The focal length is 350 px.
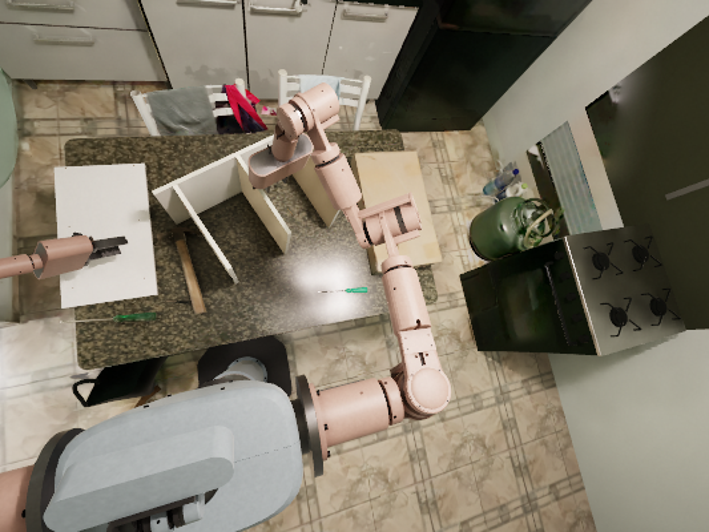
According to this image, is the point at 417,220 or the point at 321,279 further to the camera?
the point at 321,279

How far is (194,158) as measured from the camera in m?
1.251

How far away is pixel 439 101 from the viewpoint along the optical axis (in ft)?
6.910

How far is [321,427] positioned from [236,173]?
2.794 ft

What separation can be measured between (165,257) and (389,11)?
148.2 cm

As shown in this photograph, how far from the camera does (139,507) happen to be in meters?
0.335

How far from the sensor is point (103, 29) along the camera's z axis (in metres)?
1.585

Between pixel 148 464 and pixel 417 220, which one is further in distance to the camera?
pixel 417 220

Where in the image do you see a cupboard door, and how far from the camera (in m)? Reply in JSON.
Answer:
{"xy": [375, 53], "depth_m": 1.876}

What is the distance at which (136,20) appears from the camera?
5.150 feet

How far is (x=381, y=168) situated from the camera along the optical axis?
133.6cm

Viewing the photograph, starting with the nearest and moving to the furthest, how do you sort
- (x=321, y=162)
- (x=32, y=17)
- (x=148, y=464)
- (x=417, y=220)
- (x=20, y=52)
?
(x=148, y=464) → (x=321, y=162) → (x=417, y=220) → (x=32, y=17) → (x=20, y=52)

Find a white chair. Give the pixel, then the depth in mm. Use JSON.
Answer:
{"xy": [363, 96], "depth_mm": 1449}

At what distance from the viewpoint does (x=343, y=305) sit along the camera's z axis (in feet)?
4.162

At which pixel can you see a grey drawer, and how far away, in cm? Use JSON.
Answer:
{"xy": [20, 40], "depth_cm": 157.0}

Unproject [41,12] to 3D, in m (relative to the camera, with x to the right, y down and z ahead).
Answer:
(-1.279, -1.041, 1.469)

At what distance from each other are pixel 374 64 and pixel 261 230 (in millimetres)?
1303

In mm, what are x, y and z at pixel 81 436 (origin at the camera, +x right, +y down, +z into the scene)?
(-352, 221, 462)

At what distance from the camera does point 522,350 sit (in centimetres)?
181.3

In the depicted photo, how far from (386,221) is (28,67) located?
6.794 feet
